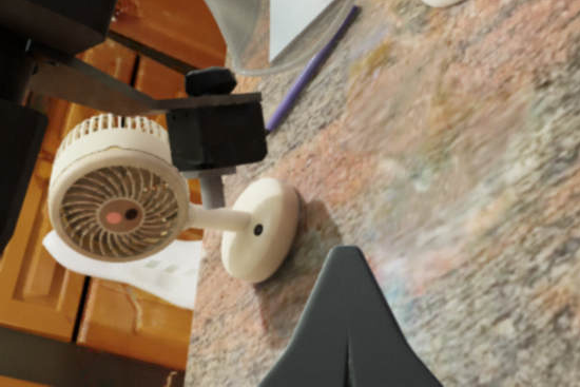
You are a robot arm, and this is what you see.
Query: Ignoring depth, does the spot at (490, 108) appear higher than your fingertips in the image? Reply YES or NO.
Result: YES.
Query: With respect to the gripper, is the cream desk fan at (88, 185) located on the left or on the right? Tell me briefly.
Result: To reach the cream desk fan at (88, 185), the hand has to go left.
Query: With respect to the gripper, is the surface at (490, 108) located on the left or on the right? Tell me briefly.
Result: To reach the surface at (490, 108), the hand has to go right.
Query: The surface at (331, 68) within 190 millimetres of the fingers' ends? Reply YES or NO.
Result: NO
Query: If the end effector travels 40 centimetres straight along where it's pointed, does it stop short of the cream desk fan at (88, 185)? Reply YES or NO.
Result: NO
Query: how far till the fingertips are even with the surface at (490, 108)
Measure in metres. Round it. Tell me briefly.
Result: Along the tool axis, the surface at (490, 108) sits beyond the tool tip by 0.24 metres.
